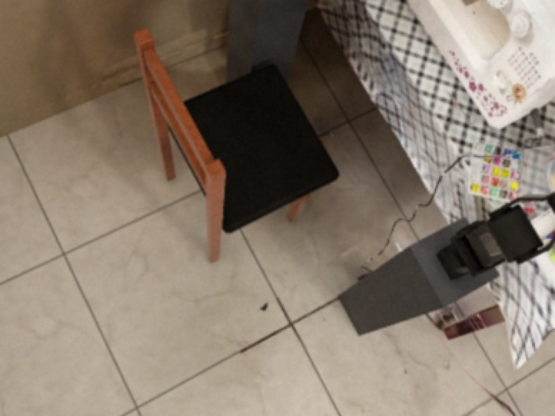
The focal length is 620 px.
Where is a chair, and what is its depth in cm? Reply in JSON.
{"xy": [241, 179], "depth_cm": 158.8}
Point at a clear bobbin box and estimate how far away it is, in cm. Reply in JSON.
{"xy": [542, 160], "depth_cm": 129.5}
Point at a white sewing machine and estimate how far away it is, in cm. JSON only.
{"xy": [538, 43], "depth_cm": 114.1}
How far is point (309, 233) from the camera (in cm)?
202.0
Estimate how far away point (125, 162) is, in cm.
199.2
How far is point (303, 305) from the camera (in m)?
1.95
